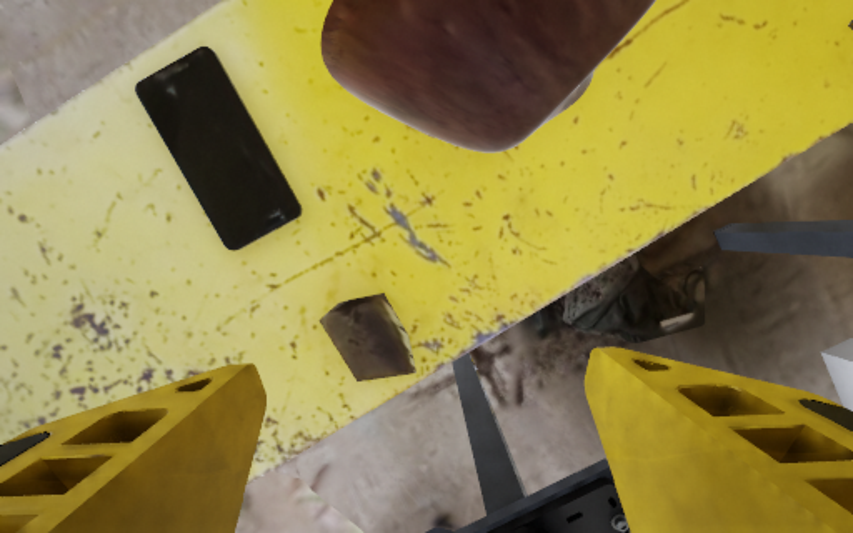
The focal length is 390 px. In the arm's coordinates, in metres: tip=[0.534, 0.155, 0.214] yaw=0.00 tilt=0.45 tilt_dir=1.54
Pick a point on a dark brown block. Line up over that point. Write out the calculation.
Dark brown block: at (374, 352)
Where the gripper would land: (422, 271)
Error right in the image ≈ -0.040 m
Error up in the image ≈ -0.058 m
Image right, in the arm's axes = (cos(yaw), sin(yaw)) = (cos(0.00), sin(0.00)) = (1.000, 0.000)
Image up, in the arm's axes = (-sin(yaw), cos(yaw)) = (0.000, 1.000)
Move = error right · image right + error up · image up = -0.040 · (1.000, 0.000) + (-0.058) · (0.000, 1.000) = (-0.040, -0.058) m
New position = tip + move = (0.534, 0.155) + (-0.040, -0.058) = (0.494, 0.097) m
Distance to move = √((-0.040)² + (-0.058)²) = 0.070 m
Already lined up (within 0.02 m)? 0.070 ≥ 0.02, so no
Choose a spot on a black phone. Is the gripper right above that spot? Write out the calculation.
Black phone: at (185, 110)
Where the gripper would land: (422, 271)
Error right in the image ≈ -0.180 m
Error up in the image ≈ 0.138 m
Image right, in the arm's axes = (cos(yaw), sin(yaw)) = (cos(0.00), sin(0.00)) = (1.000, 0.000)
Image up, in the arm's axes = (-sin(yaw), cos(yaw)) = (0.000, 1.000)
Move = error right · image right + error up · image up = -0.180 · (1.000, 0.000) + 0.138 · (0.000, 1.000) = (-0.180, 0.138) m
New position = tip + move = (0.534, 0.155) + (-0.180, 0.138) = (0.354, 0.293) m
Distance to move = √((-0.180)² + 0.138²) = 0.227 m
Lined up (within 0.02 m)? 0.227 ≥ 0.02, so no
